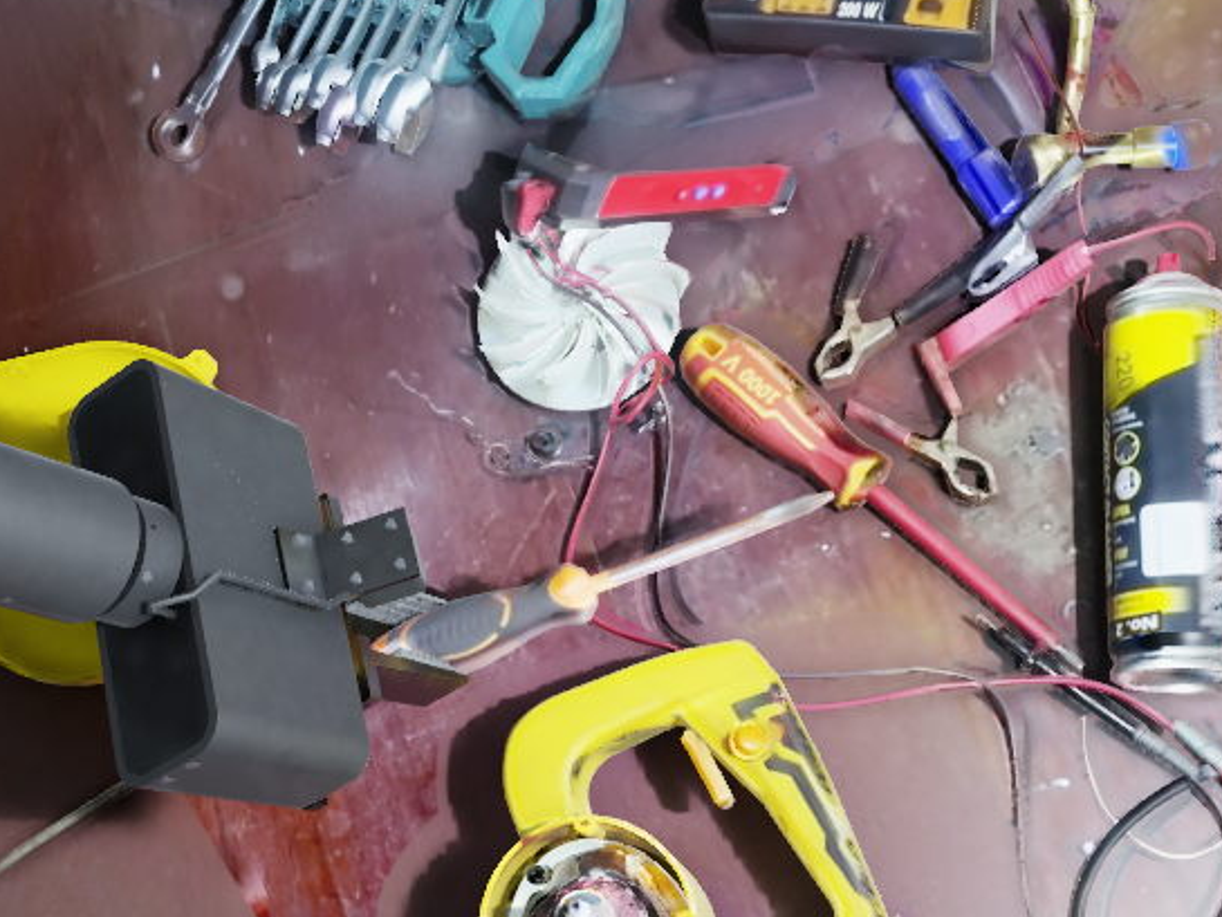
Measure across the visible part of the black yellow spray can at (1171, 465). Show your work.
Physical size ~ 18.3 cm
Opposite edges: (1166, 253), (1177, 694)
Apparent size = sqrt((1177 - 1166)**2 + (694 - 253)**2) = 441 px
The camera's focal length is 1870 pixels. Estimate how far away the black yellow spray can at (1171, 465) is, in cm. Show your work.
Distance = focal length * physical size / apparent size = 1870 * 18.3 / 441 = 77.6 cm
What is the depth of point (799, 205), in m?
0.86
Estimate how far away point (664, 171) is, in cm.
84.2
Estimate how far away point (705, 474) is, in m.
0.83
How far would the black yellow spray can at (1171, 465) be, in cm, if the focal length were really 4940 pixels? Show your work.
Distance = focal length * physical size / apparent size = 4940 * 18.3 / 441 = 205.0 cm
